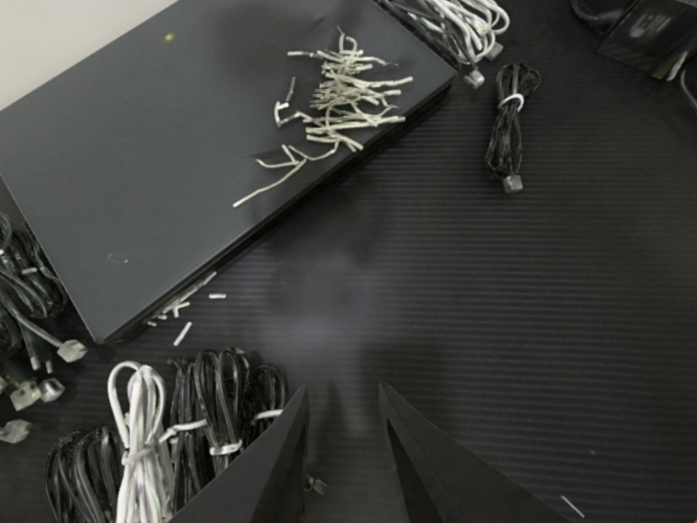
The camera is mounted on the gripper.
Operator: Going 0.09 m along the direction the fingers point: short of point (694, 344) still?
A) Yes B) No
Robot: B) No
Operator: how far to point (354, 239) from the fingertips
A) 0.069 m B) 0.399 m C) 0.222 m D) 0.124 m
Robot: D) 0.124 m
Operator: Figure out whether point (498, 307) lies left or right of the hand.
A) right B) left
Robot: A) right
